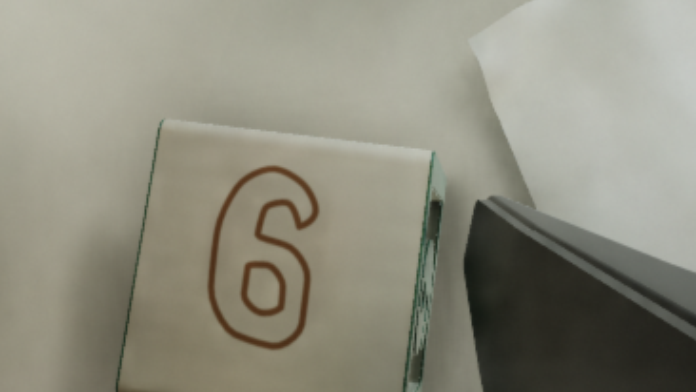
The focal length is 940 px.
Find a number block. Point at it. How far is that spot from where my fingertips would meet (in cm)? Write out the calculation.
Where the fingertips would meet: at (206, 228), depth ≈ 10.0 cm
Number block: at (343, 303), depth ≈ 9.6 cm
Forward = object depth - fingertip depth = 9.6 - 10.0 = -0.4 cm
Right of the fingertips ≈ 1.4 cm
Down from the fingertips ≈ 0.7 cm
Straight-line distance = sqrt(forward^2 + right^2 + down^2) = sqrt((-0.4)^2 + 1.4^2 + 0.7^2) = 1.6 cm
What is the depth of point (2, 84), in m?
0.14
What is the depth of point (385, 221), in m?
0.10
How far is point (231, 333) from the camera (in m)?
0.10
